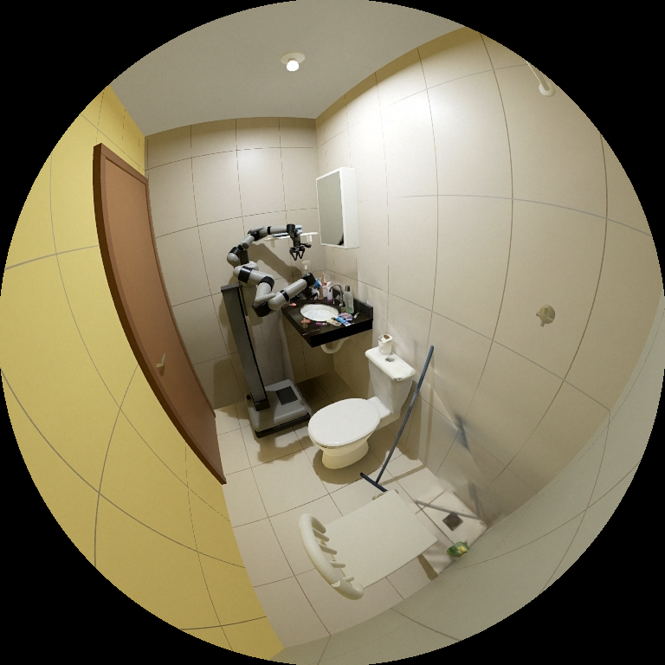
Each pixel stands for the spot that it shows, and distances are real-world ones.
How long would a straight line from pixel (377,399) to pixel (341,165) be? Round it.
The distance is about 169 centimetres.
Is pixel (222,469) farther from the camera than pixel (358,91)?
Yes.
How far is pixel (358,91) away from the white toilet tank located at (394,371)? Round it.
Straight line: 178 centimetres.
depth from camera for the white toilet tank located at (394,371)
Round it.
Around 126 centimetres.
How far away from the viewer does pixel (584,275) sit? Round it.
About 38 centimetres from the camera.
